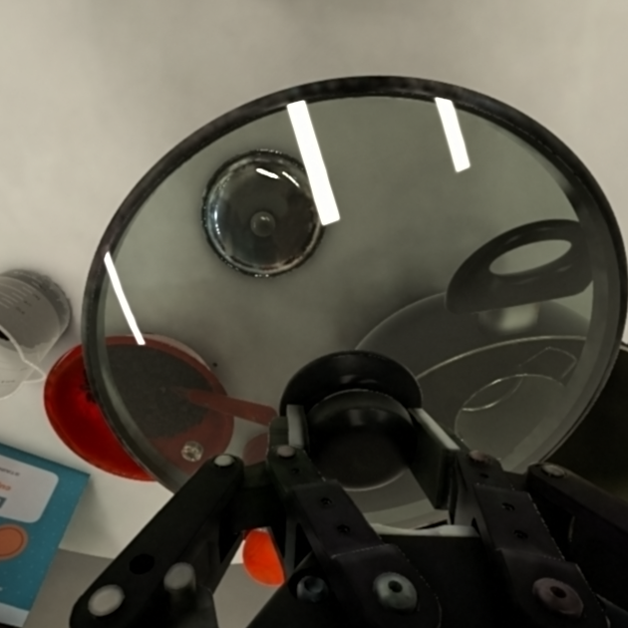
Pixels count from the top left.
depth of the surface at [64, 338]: 0.34 m
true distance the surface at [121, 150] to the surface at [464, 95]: 0.24 m
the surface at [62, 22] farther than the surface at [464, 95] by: 0.11 m
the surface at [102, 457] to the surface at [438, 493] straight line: 0.33 m
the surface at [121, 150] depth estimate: 0.28 m
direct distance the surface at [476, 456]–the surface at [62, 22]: 0.33 m
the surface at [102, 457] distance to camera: 0.34 m
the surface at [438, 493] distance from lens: 0.13 m
